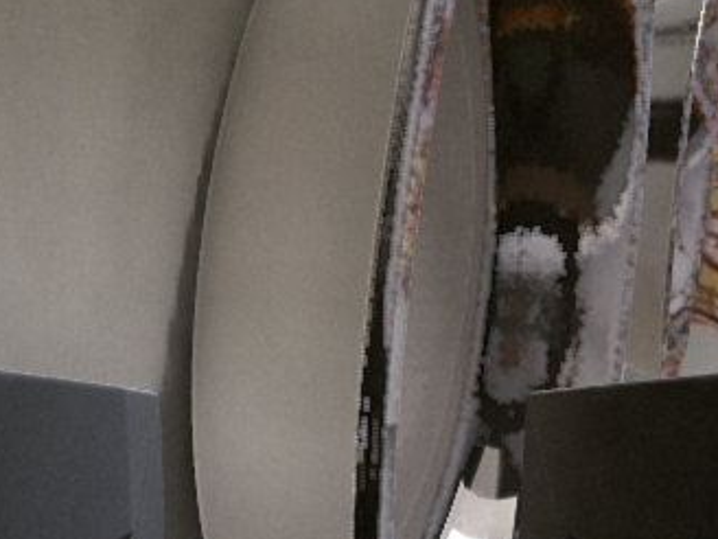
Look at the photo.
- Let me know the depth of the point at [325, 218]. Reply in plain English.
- Roughly 95 mm from the viewpoint.
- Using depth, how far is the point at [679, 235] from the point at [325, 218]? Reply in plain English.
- Straight line: 385 mm.
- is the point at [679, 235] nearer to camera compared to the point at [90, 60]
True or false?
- false
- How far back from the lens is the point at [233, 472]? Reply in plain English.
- 105 mm from the camera.
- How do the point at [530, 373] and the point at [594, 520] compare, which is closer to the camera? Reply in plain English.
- The point at [594, 520] is the nearer one.
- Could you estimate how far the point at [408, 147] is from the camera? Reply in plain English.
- Close to 79 mm.
